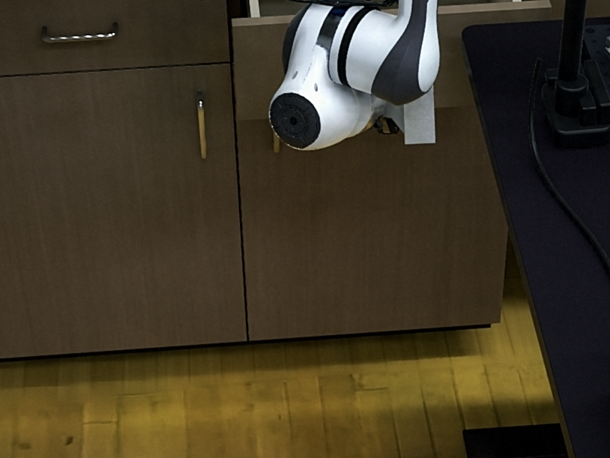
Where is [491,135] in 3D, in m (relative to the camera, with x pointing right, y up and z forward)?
(0.225, 0.113, 1.910)

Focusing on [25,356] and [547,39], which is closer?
[547,39]

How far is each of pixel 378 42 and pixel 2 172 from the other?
0.83m

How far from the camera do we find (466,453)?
2477 millimetres

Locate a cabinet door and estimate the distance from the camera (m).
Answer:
(85, 170), 2.442 m

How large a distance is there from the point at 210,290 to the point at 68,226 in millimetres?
267

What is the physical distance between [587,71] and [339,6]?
1.029ft

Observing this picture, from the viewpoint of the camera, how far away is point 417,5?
181.0cm

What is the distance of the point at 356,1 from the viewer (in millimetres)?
1862

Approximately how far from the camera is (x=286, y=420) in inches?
105.24

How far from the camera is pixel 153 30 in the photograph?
2291 millimetres

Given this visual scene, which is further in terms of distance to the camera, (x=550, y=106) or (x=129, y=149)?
(x=129, y=149)

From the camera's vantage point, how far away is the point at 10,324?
8.632 ft

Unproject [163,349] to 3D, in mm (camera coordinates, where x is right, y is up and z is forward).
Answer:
(-251, -214, 2806)

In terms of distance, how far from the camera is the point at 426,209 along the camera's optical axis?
254.6 centimetres

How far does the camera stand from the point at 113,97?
2360 millimetres

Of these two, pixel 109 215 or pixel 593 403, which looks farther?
pixel 109 215
